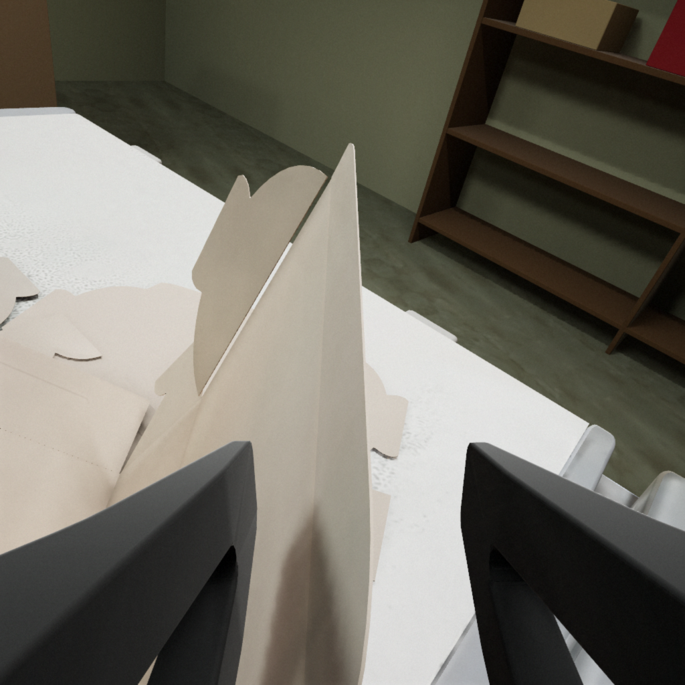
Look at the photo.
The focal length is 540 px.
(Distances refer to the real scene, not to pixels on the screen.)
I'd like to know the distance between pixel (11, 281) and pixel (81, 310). 0.06 m
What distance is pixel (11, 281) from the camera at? 0.42 m
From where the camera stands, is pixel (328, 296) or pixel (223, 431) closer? Pixel (328, 296)
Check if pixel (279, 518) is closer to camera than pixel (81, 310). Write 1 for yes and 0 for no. 1
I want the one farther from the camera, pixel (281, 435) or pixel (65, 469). Pixel (65, 469)
